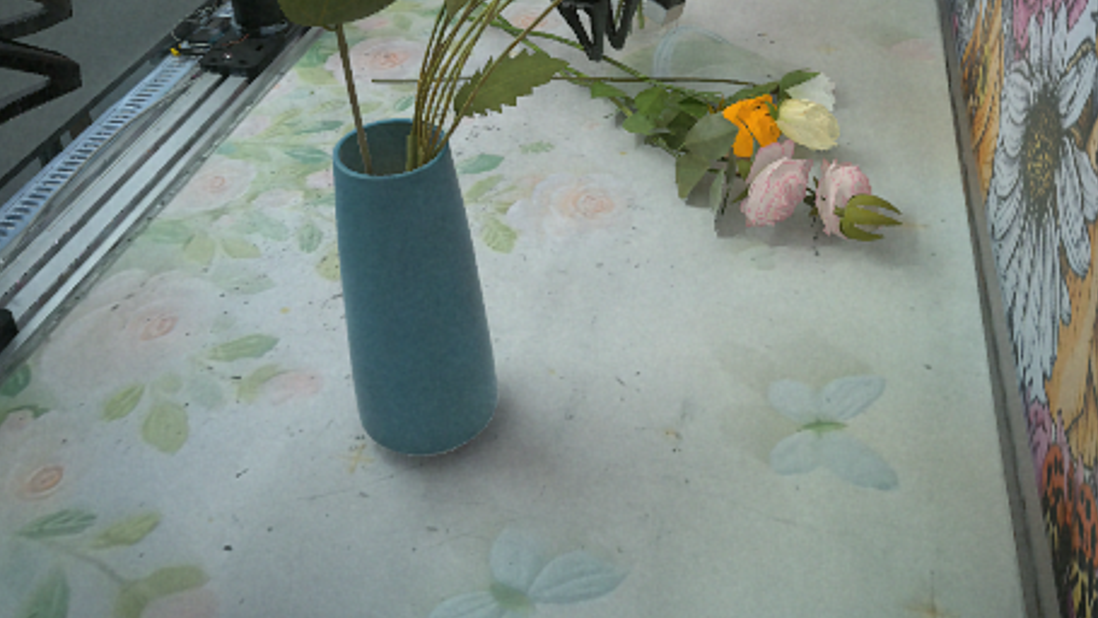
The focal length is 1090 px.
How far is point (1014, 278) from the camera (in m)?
0.843
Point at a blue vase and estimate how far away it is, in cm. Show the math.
Pixel: (404, 399)
Endpoints: (387, 118), (435, 453)
Size in pixels = sqrt((435 - 387)**2 + (453 - 118)**2) = 338 px
True size ~ 22.2 cm
Depth = focal length * true size / size in pixels = 1090 * 22.2 / 338 = 71.6 cm
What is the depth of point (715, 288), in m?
0.861
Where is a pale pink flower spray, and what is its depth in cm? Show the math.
Pixel: (787, 184)
Endpoints: (755, 226), (789, 140)
Size in pixels = sqrt((789 - 755)**2 + (226 - 140)**2) = 92 px
True size ~ 7.8 cm
Depth = focal length * true size / size in pixels = 1090 * 7.8 / 92 = 92.4 cm
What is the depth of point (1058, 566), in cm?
65.6
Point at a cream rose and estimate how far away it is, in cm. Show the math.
Pixel: (809, 119)
Endpoints: (765, 101), (837, 137)
Size in pixels = sqrt((837 - 765)**2 + (137 - 101)**2) = 80 px
True size ~ 7.8 cm
Depth = focal length * true size / size in pixels = 1090 * 7.8 / 80 = 106.3 cm
